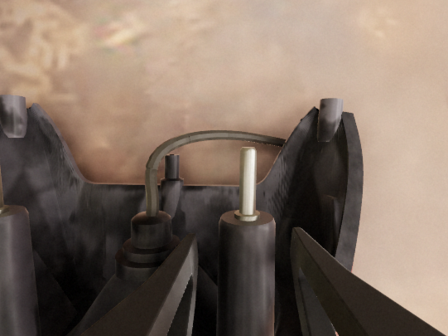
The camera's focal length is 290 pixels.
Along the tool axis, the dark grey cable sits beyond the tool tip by seven centimetres.
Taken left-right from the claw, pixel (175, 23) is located five centimetres left.
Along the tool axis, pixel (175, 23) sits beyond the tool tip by sixteen centimetres.
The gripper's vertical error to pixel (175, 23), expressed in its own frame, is seven centimetres up.
